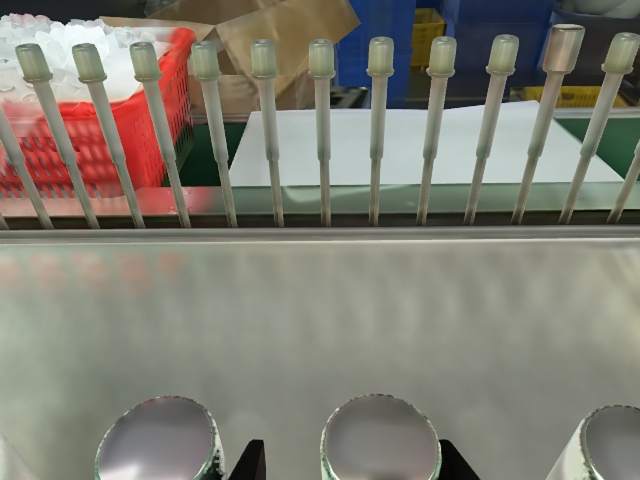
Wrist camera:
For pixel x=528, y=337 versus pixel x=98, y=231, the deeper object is pixel x=98, y=231.
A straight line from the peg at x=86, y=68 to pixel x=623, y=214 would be 0.560 m long.
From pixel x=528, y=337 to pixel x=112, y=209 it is 0.467 m.
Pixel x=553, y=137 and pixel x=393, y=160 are 0.287 m apart.
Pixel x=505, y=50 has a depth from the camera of 0.382 m.
